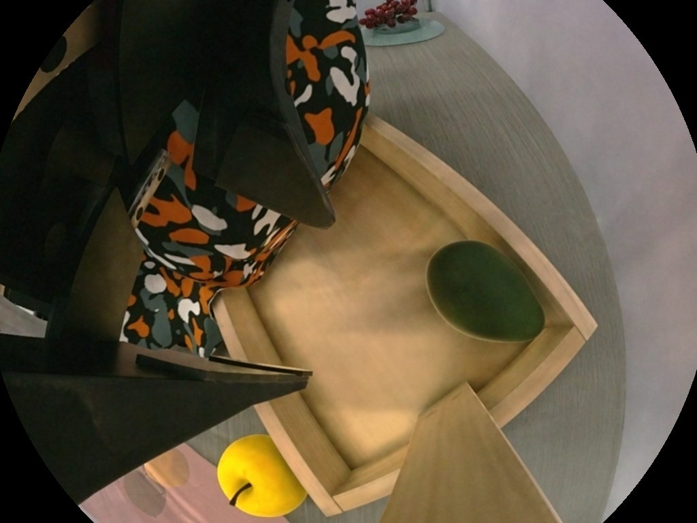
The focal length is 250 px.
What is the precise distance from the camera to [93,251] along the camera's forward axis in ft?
0.127

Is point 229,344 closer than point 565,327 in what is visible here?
No

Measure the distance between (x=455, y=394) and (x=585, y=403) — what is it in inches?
5.48

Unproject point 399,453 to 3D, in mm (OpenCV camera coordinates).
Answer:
(38, 143, 146)

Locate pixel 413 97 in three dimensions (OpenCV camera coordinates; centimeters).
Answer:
(9.2, -23.4, 29.7)

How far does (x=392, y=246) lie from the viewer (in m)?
0.226

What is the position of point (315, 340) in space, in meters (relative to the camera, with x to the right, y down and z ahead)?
(-0.030, 0.071, 0.217)

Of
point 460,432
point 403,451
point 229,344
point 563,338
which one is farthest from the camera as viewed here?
point 229,344

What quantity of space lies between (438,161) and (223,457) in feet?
0.989

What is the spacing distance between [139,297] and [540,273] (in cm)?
39.2

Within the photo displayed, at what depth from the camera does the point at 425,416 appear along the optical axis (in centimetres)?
15.1

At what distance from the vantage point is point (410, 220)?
22.9cm

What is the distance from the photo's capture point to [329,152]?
0.643 feet

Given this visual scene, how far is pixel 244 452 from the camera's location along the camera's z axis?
0.463 feet

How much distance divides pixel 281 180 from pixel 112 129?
0.071 m

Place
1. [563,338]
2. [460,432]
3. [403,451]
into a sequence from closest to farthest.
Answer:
[460,432], [563,338], [403,451]

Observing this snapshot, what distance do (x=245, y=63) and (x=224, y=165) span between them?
0.159 ft

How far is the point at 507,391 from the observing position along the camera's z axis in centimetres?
12.2

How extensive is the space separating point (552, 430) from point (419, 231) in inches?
8.81

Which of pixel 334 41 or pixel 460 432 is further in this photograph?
pixel 334 41

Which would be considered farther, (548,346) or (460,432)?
(548,346)

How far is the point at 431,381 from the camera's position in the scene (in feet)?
0.580

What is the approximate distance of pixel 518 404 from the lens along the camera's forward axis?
0.113 m
